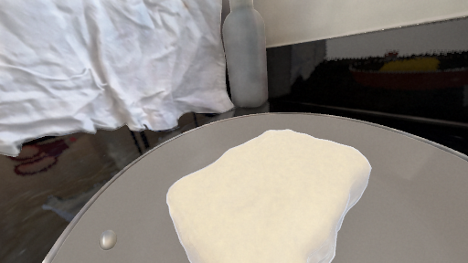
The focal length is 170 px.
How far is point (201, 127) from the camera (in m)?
0.17
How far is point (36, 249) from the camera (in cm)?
10.8
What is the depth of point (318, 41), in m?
0.24
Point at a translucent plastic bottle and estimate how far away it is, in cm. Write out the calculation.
Position in the image: (252, 83)
Edge pixels: (225, 54), (265, 52)
Size in pixels = sqrt((265 - 225)**2 + (54 - 52)**2) = 40 px
Physical size ~ 7.1 cm
Depth = focal length * physical size / size in pixels = 170 * 7.1 / 40 = 30.2 cm
